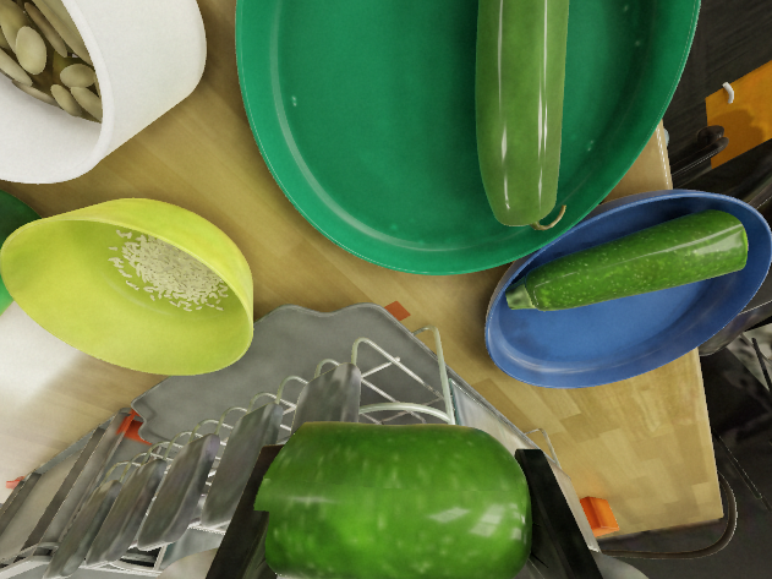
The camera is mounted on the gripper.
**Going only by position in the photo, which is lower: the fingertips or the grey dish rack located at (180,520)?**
The grey dish rack located at (180,520) is lower in the photo.

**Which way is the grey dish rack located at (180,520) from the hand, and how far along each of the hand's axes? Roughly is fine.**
Approximately 5 inches to the left, 4 inches down and 2 inches forward.

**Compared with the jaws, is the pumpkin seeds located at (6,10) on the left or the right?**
I'm going with left.

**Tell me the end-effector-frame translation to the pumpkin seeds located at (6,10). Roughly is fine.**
The fingertips will meet the pumpkin seeds located at (6,10) after a gripper-frame move of 5 inches to the left, 5 inches up and 2 inches forward.

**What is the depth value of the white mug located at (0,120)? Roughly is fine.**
It's 4 inches away.

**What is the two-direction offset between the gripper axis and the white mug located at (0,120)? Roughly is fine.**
The alignment correction needed for the white mug located at (0,120) in the tool frame is 5 inches to the left and 4 inches up.

